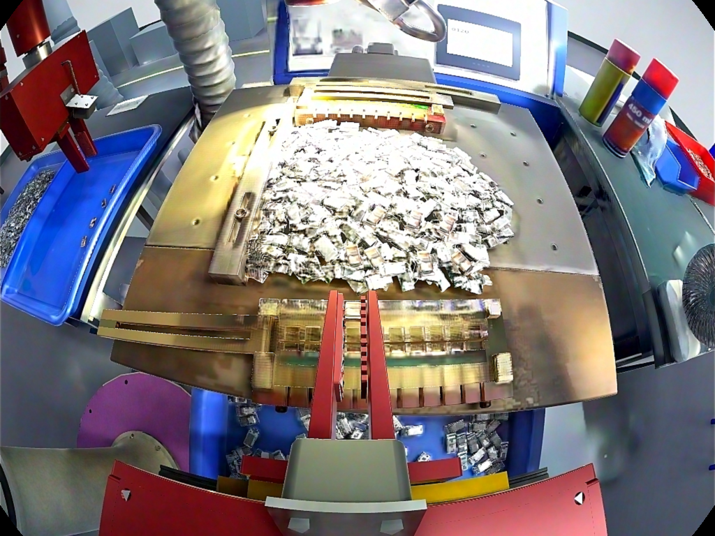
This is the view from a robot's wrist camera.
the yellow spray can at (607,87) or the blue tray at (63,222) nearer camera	The blue tray
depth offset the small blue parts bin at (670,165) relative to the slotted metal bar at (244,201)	13.1 cm
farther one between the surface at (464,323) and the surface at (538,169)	The surface at (538,169)
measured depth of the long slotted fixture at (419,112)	25.8 cm
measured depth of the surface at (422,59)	38.8 cm
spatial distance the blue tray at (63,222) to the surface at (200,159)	32.4 cm
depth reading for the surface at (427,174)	21.5 cm
